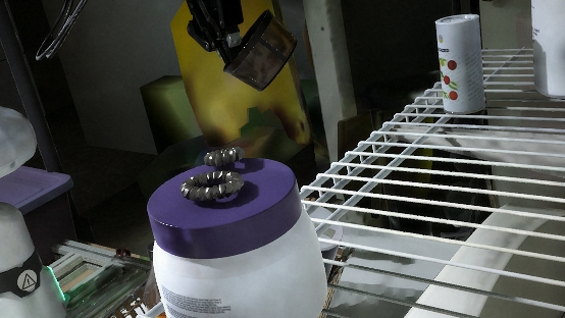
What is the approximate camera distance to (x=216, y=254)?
14.98 inches

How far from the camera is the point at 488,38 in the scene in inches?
85.30

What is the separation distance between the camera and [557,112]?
2.122 metres

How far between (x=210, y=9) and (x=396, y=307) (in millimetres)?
459

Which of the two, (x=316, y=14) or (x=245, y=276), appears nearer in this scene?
(x=245, y=276)

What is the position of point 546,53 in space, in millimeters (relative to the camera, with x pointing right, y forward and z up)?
(248, 677, 99)

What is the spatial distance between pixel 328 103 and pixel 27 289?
1.467 metres

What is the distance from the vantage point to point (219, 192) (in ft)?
1.290

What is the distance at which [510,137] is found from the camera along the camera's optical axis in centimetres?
65.4

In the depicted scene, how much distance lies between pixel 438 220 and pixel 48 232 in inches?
48.06

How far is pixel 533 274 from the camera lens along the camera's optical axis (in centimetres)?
79.0

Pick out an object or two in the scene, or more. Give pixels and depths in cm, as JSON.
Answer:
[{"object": "white jar", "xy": [241, 317], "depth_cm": 39.1}, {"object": "small white cylinder", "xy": [466, 76], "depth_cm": 68.4}, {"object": "small dark container", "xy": [265, 56], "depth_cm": 80.6}]

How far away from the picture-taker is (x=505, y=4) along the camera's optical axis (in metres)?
2.089

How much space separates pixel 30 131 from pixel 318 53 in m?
1.370

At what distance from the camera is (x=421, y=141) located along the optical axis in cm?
66.5

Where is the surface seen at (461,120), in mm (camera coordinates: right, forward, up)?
(595, 2384, 127)

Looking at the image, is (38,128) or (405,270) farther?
(38,128)
